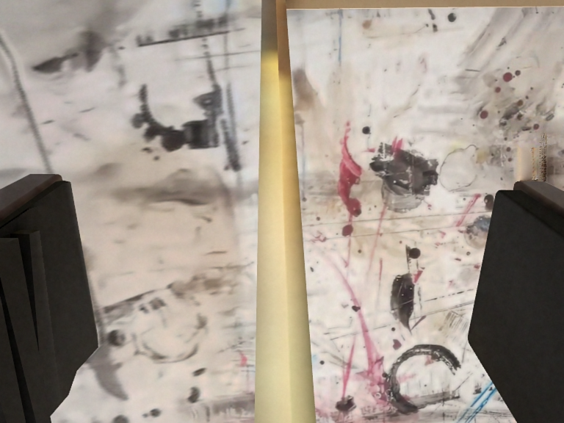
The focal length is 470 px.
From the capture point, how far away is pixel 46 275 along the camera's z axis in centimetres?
5.6

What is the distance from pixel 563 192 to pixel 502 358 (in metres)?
0.023

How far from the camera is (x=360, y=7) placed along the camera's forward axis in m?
0.241

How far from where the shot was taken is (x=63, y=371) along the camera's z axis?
0.199ft

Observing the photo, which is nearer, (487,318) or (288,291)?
(487,318)

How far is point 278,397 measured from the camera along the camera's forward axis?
0.084 metres

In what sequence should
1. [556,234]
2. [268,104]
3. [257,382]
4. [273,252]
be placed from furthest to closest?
[268,104]
[273,252]
[257,382]
[556,234]

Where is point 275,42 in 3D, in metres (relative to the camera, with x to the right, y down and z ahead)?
(-0.003, -0.064, 0.178)

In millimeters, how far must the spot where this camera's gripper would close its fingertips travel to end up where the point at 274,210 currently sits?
49

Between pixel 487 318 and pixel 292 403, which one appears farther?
pixel 292 403

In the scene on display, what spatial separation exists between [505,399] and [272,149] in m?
0.090

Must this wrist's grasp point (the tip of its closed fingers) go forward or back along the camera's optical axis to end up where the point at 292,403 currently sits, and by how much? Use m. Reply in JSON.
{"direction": "forward", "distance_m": 0.026}

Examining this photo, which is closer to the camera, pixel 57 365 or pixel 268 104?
pixel 57 365

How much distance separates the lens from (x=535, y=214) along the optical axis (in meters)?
0.055

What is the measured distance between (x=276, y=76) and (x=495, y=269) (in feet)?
0.379

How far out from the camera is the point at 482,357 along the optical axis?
0.068 meters

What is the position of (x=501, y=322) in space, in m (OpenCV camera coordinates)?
(0.029, 0.015, 0.062)

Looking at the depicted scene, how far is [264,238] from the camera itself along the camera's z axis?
0.361 feet

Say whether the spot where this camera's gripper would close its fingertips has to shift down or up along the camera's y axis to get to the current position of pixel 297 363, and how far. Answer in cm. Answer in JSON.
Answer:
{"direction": "down", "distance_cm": 2.5}

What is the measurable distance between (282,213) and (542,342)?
2.80 inches

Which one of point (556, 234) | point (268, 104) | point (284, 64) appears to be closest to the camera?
point (556, 234)

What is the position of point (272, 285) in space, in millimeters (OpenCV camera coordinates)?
(-2, 16, 101)

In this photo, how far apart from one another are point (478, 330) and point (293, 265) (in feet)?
0.184

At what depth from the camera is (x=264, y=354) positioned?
9.0 centimetres

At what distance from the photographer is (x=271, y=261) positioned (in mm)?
105

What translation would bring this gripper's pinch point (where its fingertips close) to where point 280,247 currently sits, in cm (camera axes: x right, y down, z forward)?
(-0.1, 0.0, 4.0)
